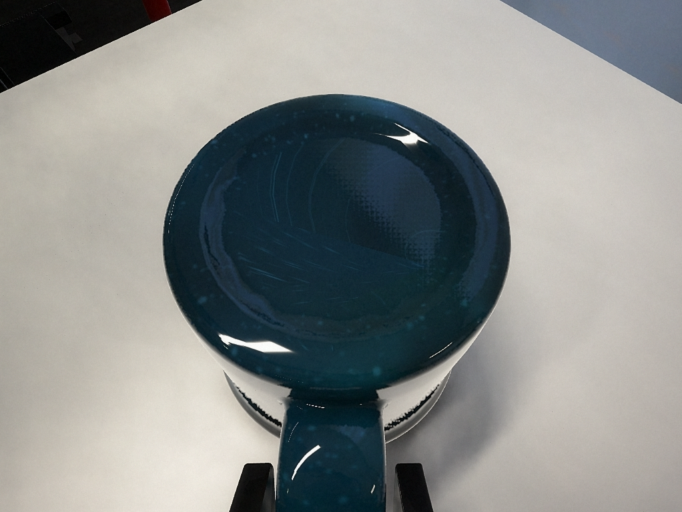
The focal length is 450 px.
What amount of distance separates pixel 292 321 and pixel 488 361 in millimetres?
120

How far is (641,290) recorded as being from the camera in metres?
0.21

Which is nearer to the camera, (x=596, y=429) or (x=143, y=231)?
(x=596, y=429)

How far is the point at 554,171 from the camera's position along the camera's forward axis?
246 mm

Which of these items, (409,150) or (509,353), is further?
(509,353)

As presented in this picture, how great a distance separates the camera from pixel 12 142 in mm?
254

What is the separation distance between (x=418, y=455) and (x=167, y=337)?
0.12 meters

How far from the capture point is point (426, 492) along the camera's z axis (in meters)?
0.11

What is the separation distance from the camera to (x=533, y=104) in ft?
0.89

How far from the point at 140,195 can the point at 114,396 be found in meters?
0.10

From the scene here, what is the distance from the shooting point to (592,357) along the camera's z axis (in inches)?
7.69

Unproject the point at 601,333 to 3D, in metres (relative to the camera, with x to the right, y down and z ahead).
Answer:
(0.117, 0.035, 0.201)

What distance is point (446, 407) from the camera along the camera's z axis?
0.18 meters

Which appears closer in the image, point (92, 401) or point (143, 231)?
point (92, 401)

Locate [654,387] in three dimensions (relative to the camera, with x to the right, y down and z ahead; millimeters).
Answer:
(133, 56, 189)

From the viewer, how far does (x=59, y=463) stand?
174 mm

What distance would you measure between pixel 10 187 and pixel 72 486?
16.0cm
